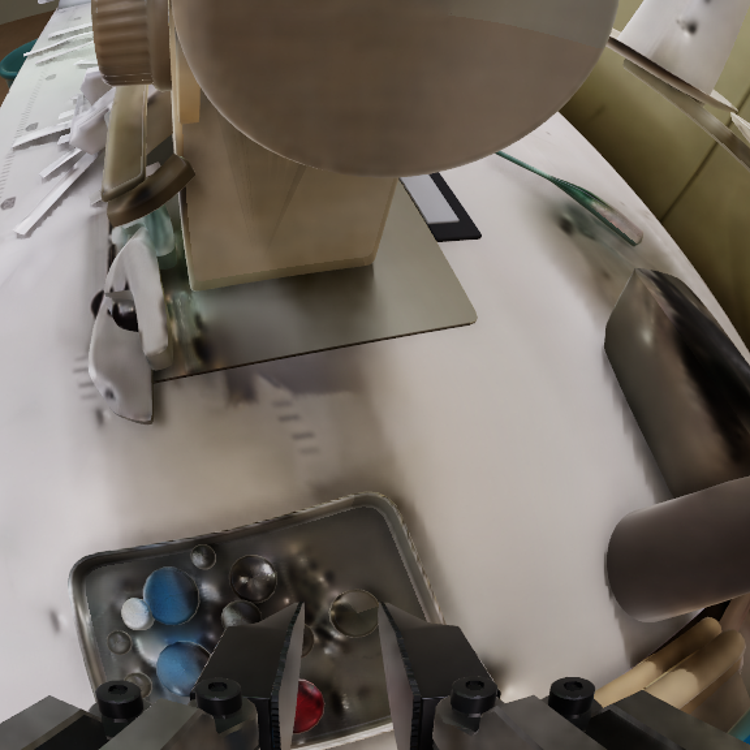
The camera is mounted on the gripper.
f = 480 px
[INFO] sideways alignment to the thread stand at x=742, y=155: 22.6 cm right
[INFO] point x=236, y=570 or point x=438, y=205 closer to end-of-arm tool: point x=236, y=570
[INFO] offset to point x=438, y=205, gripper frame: 6.2 cm right, then 18.4 cm up, then 14.4 cm forward
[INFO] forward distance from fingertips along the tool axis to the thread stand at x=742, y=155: 4.1 cm
